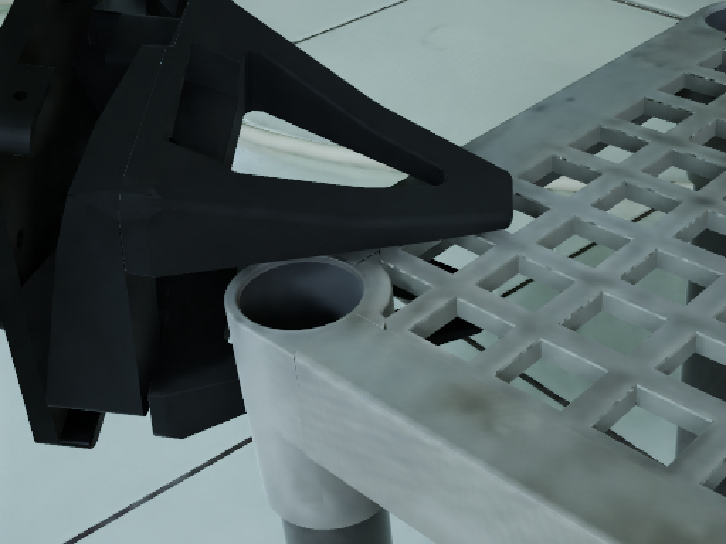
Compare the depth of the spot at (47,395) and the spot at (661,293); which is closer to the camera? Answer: spot at (47,395)
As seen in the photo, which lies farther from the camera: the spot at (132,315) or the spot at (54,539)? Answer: spot at (54,539)
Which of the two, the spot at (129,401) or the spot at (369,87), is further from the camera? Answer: spot at (369,87)
